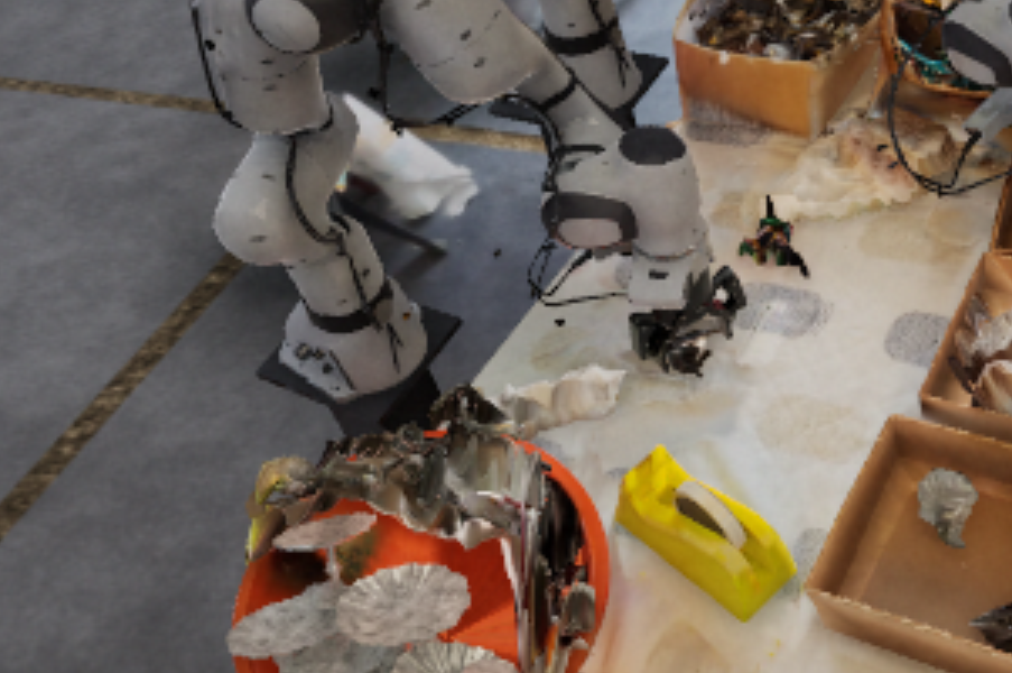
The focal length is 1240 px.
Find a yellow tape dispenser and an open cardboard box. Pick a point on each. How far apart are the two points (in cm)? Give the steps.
Yellow tape dispenser: pixel (714, 550), depth ≈ 127.9 cm
Open cardboard box: pixel (875, 587), depth ≈ 130.0 cm
Gap across the image ≈ 17.8 cm
Depth gap = 130.0 - 127.9 = 2.1 cm
Distance = √(gap across the image² + depth gap²) = √(17.8² + 2.1²) = 17.9 cm
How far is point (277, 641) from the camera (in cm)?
128.8
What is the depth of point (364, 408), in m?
1.67
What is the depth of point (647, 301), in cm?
138.7
